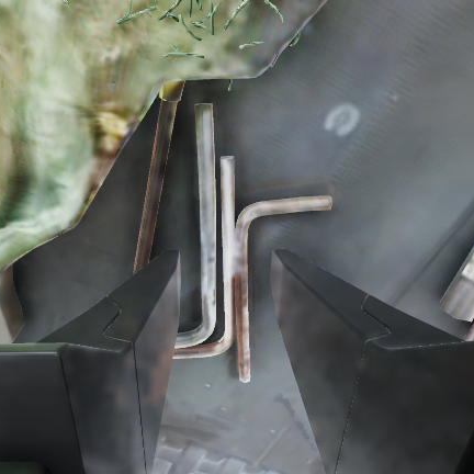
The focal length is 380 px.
Teleop here — fingers closer to the spot at (263, 399) or the spot at (363, 237)?
(1) the spot at (263, 399)
(2) the spot at (363, 237)
2
Work out how much the end effector should move sideways and vertically to point at the spot at (259, 271). (Unit: cm)
Right: 1.1cm, then down: 0.5cm
